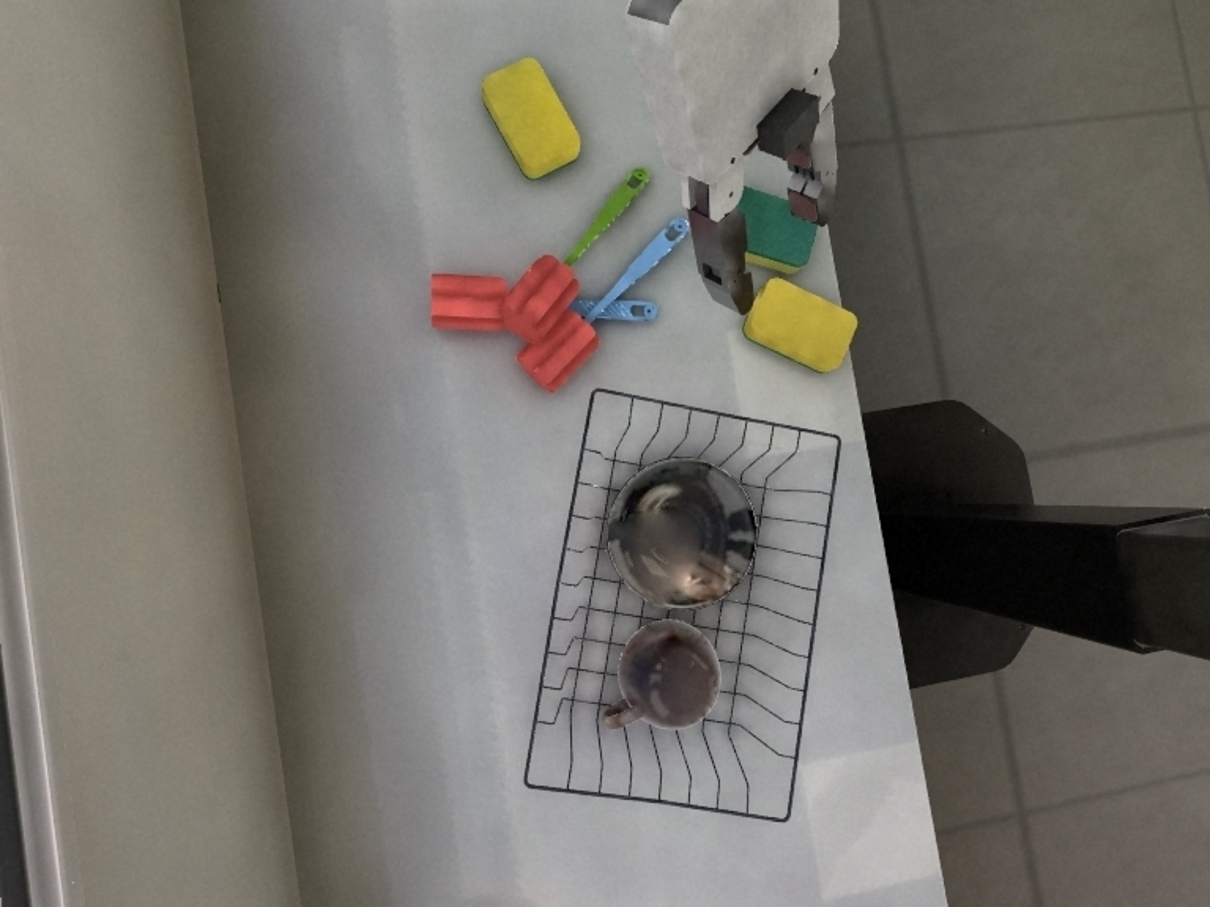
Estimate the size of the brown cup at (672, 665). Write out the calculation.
Actual size ≈ 10.1 cm
Edges: (654, 725), (685, 623)
Apparent size = √((685 − 654)² + (725 − 623)²) = 107 px
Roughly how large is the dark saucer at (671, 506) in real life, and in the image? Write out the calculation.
Actual size ≈ 15.7 cm
Edges: (682, 456), (682, 610)
Apparent size = 610 − 456 = 154 px
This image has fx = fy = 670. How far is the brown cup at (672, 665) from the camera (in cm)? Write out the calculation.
Distance = focal length × actual size / apparent size = 670 × 10.1 / 107 = 63.2 cm
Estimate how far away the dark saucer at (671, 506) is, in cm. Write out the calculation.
Distance = focal length × actual size / apparent size = 670 × 15.7 / 154 = 68.3 cm
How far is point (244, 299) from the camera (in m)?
0.68
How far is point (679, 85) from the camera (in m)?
0.41
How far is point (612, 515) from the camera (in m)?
0.68
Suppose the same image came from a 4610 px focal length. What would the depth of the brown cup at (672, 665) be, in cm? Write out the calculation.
Distance = focal length × actual size / apparent size = 4610 × 10.1 / 107 = 435.1 cm
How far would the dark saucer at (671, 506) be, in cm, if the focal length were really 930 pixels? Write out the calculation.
Distance = focal length × actual size / apparent size = 930 × 15.7 / 154 = 94.8 cm
